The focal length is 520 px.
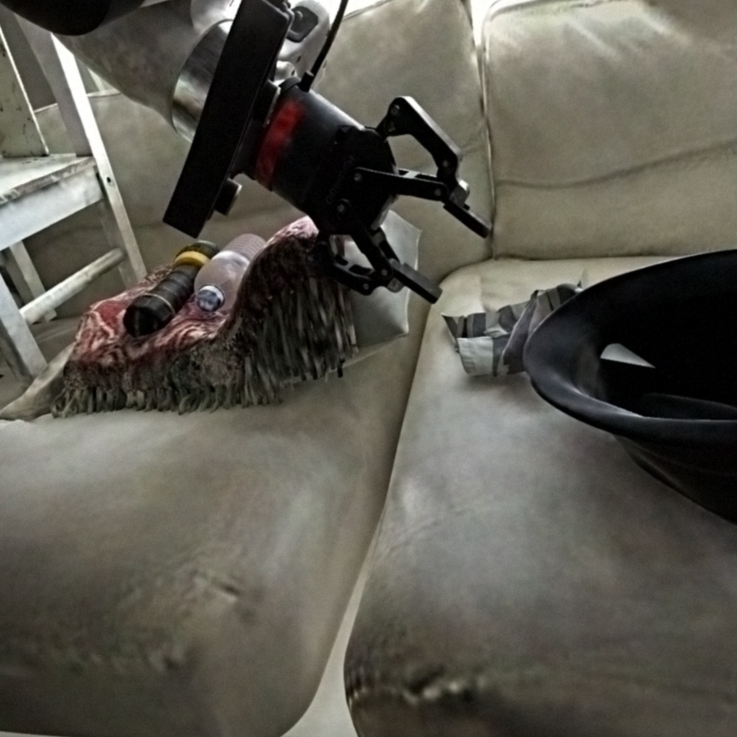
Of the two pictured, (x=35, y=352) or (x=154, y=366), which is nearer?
(x=154, y=366)

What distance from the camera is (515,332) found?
0.503m

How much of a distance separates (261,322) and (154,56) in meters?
0.237

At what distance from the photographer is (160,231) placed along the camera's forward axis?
945mm

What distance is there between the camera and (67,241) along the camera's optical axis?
3.251 ft

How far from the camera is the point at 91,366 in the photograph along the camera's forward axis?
22.57 inches

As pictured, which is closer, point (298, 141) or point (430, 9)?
point (298, 141)

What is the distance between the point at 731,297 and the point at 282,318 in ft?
1.201

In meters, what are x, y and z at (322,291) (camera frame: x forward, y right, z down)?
(0.482, -0.042, -0.072)

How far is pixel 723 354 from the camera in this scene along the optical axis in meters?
0.387

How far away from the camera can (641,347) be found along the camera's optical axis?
43.6 centimetres

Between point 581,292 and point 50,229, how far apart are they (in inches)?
37.82

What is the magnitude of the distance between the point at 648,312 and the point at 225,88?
1.155 feet

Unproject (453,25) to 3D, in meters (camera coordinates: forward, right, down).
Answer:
(0.719, 0.119, -0.478)

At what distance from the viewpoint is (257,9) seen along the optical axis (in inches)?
10.10

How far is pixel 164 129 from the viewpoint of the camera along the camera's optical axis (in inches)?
33.30

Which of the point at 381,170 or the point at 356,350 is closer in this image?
the point at 381,170

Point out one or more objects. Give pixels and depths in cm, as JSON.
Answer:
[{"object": "red patterned cloth", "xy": [124, 362], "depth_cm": 57.0}]
